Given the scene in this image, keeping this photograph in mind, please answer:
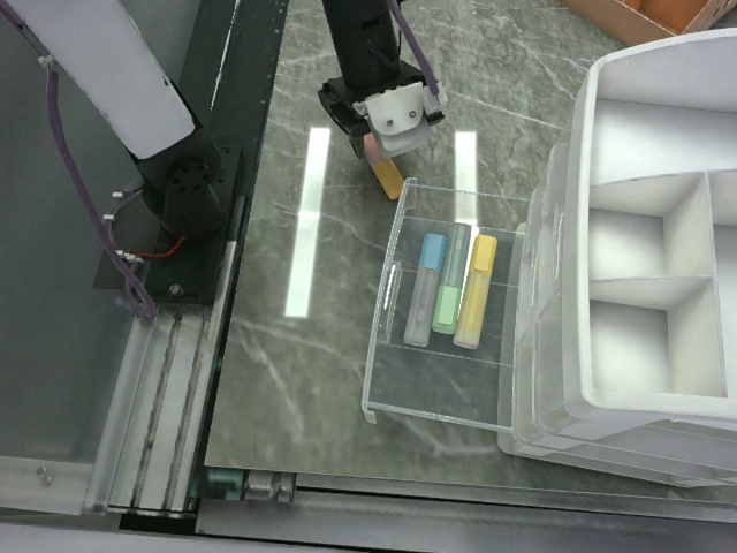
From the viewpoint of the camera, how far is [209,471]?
1.560 feet

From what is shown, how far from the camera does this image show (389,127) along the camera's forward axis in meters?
0.414

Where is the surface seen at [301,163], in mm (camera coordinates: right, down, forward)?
(-79, -133, 597)

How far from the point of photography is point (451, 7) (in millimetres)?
688

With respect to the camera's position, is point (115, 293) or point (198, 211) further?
point (115, 293)

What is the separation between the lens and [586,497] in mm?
451

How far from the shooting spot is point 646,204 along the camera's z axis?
310 millimetres

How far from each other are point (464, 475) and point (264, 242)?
31.1cm

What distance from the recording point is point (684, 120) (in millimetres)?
347

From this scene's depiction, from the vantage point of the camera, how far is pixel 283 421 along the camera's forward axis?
479 mm

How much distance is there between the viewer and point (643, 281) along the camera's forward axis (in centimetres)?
26.8

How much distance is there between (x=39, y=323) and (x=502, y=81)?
0.594 m

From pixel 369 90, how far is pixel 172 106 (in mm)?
174

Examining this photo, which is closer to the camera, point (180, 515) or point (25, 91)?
point (180, 515)

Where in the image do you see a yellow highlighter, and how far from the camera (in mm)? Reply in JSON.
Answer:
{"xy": [470, 304], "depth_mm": 487}

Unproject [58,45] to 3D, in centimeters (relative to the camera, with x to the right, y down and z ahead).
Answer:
(-19.4, -14.4, 31.7)

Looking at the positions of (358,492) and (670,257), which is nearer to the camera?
(670,257)

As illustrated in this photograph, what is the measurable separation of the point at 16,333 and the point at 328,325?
0.323 meters
